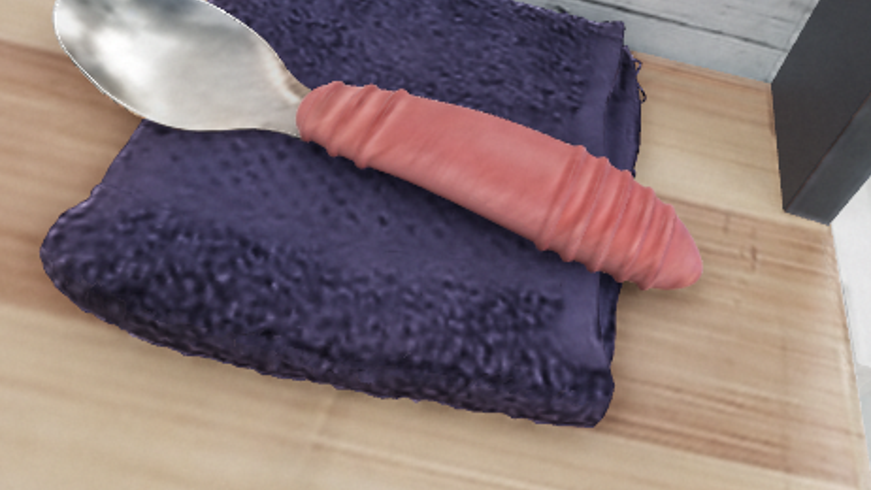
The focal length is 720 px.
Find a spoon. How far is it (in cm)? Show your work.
Location: (596, 223)
Opposite edges: (52, 13), (701, 262)
Apparent span = √((701 − 52)² + (262 − 13)²) = 695 px
Real span ≈ 13.6 cm
Depth = focal length × real span ÷ apparent span = 720 × 13.6 ÷ 695 = 14.1 cm
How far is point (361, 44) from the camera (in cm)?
16.9
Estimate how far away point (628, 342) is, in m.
0.145
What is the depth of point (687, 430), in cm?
13.5
